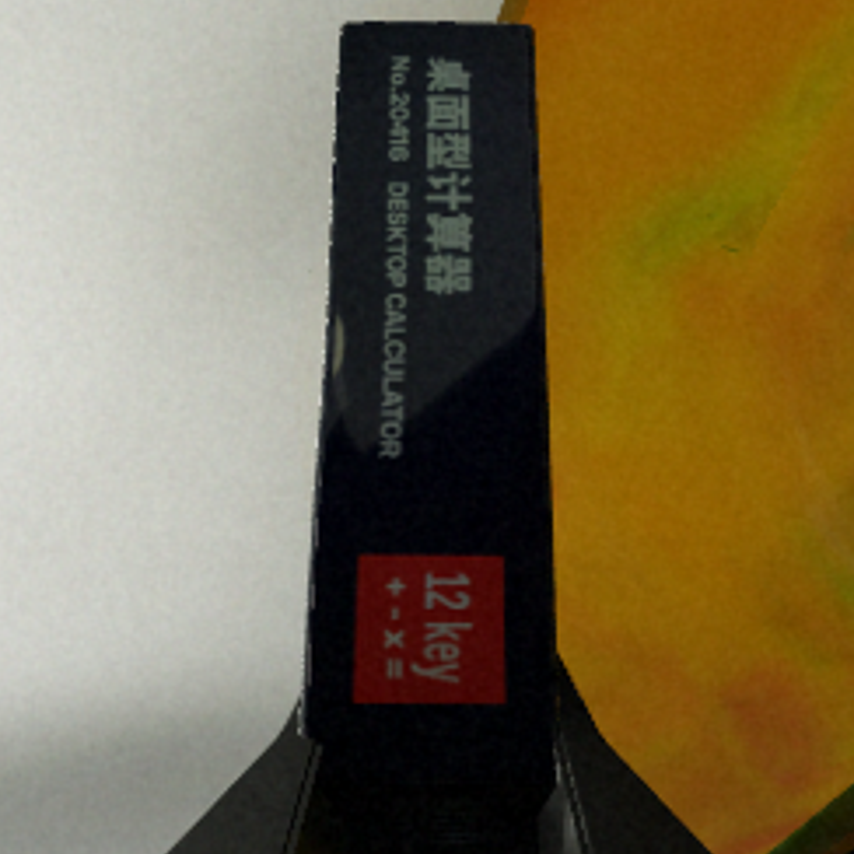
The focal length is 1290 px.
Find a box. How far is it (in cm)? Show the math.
Location: (467, 369)
Endpoints: (315, 460), (549, 460)
Apparent span = 549 - 315 = 234 px
Actual span ≈ 3.6 cm
Depth = focal length × actual span / apparent span = 1290 × 3.6 / 234 = 19.8 cm
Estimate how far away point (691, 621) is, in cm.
42.5
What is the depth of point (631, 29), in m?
0.36
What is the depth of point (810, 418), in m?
0.46
